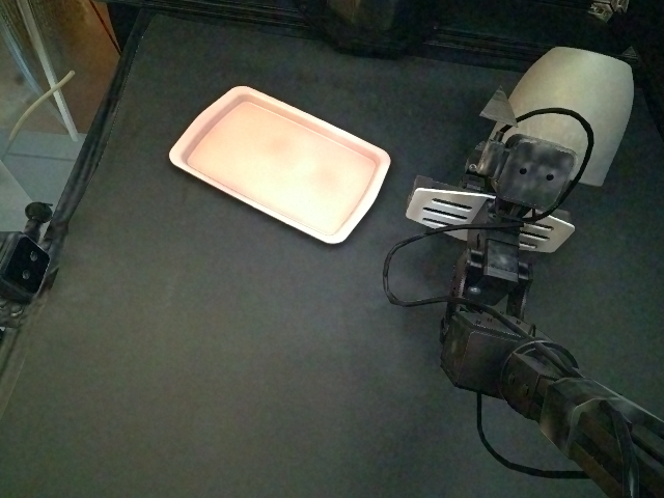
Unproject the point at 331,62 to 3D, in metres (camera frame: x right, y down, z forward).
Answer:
(-0.001, -0.257, 0.607)

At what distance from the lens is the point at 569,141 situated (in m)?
0.406

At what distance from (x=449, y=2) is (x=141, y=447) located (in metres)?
0.759

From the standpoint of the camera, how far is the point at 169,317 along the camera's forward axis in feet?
1.315

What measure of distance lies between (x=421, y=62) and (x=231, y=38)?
26.8 cm

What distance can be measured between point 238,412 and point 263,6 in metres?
0.542

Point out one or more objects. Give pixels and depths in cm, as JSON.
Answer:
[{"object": "pale pink rectangular tray", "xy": [245, 141], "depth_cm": 51.3}]

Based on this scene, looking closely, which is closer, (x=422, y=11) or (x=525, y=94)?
(x=525, y=94)

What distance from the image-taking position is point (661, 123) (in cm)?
62.5

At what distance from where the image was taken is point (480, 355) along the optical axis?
26.1 cm

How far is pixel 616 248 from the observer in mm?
508

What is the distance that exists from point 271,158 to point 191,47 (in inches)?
8.59

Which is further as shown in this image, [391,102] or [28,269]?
[391,102]

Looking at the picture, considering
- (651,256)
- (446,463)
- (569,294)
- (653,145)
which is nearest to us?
(446,463)

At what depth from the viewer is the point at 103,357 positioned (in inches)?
14.82

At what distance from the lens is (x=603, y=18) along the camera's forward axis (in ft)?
2.492

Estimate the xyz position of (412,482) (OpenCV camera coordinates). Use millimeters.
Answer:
(66, 191, 358)

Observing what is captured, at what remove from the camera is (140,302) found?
40.4cm
